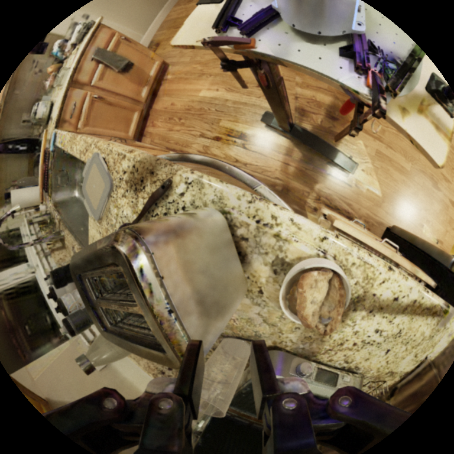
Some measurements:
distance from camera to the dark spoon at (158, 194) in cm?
Around 34.6 centimetres

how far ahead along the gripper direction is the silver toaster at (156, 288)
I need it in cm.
Around 6.7 centimetres

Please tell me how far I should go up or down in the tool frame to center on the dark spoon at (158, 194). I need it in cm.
12.6 centimetres up

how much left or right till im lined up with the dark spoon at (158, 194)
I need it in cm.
14.0 centimetres to the left

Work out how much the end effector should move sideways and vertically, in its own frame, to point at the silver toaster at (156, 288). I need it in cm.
6.3 centimetres to the left; 1.0 centimetres up

